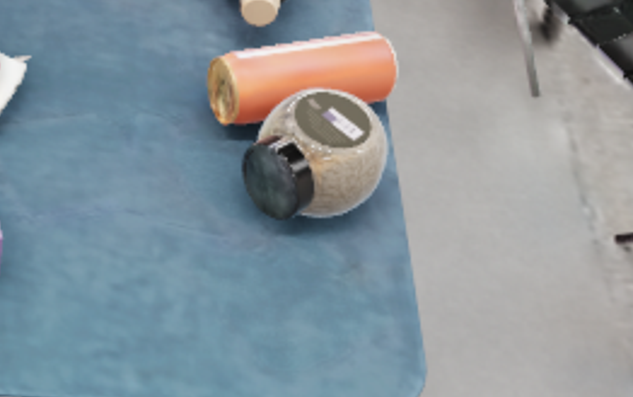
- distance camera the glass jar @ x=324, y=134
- 1.26 m
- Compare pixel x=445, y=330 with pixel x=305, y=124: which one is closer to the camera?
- pixel x=305, y=124
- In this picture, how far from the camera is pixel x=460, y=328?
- 2.24 m
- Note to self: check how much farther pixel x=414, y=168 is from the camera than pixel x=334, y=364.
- 1.25 m
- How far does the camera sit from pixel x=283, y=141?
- 1.25 m
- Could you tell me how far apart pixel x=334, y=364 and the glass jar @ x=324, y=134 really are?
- 0.18 m
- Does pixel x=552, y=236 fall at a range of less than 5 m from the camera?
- yes
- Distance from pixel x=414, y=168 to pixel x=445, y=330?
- 0.30 m
